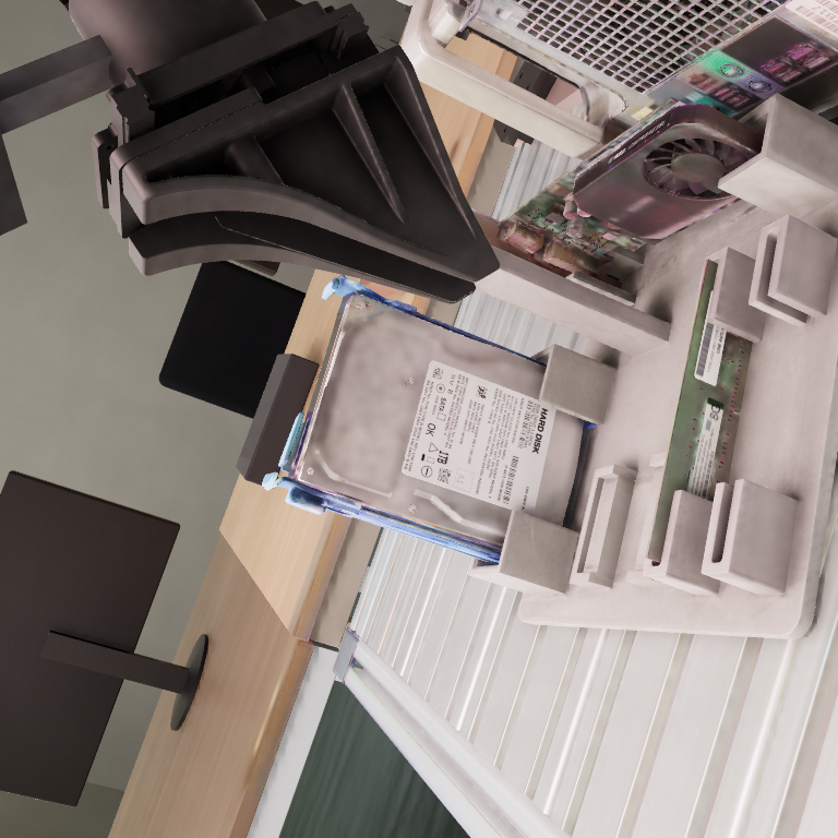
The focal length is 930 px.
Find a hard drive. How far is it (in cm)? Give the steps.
Position in the image: (399, 451)
Endpoints: (314, 389), (573, 478)
Size in the image = √((573 - 314)² + (478 - 389)²) = 274 px
Real size ≈ 14.4 cm
Distance = focal length × real size / size in the image = 930 × 14.4 / 274 = 48.9 cm
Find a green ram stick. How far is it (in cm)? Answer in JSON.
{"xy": [705, 395], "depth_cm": 38.5}
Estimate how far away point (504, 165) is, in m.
1.344
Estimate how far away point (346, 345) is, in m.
0.464
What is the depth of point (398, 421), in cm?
46.4
